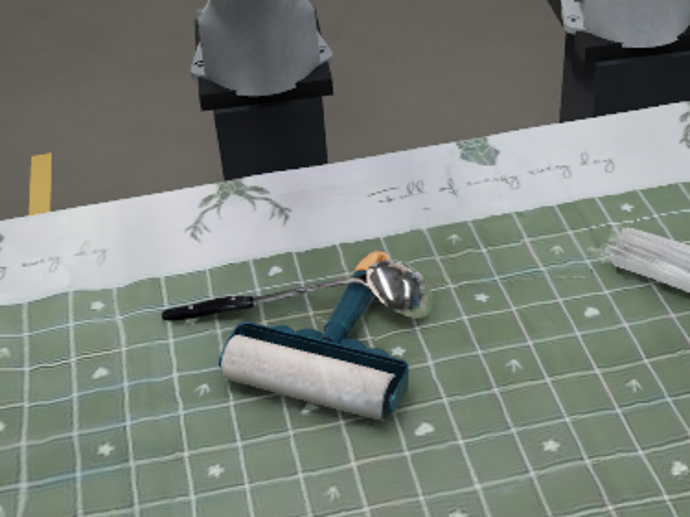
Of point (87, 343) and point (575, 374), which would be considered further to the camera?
point (87, 343)

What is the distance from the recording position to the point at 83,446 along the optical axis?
1.01 m

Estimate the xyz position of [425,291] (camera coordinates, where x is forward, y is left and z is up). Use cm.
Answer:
(111.0, -8.0, -3.3)

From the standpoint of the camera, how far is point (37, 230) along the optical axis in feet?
4.14

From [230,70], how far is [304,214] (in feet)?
0.87

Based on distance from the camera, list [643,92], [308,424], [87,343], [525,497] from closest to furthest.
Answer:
[525,497] → [308,424] → [87,343] → [643,92]

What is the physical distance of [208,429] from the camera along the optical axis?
1021 millimetres

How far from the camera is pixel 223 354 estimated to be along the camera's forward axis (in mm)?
1040

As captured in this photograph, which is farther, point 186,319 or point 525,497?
point 186,319

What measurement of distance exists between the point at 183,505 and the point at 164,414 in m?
0.11

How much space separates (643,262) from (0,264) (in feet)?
2.23

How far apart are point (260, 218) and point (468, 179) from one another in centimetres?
24.2

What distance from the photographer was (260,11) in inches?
53.62

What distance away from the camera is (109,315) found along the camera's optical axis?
1147 millimetres

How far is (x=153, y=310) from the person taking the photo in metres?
1.15

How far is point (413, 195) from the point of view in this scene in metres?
1.27

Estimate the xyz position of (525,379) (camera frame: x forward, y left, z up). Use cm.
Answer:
(104.2, -16.7, -11.2)

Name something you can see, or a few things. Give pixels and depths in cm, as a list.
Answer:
- ladle (391,280): 109.4 cm
- lint roller (258,348): 103.4 cm
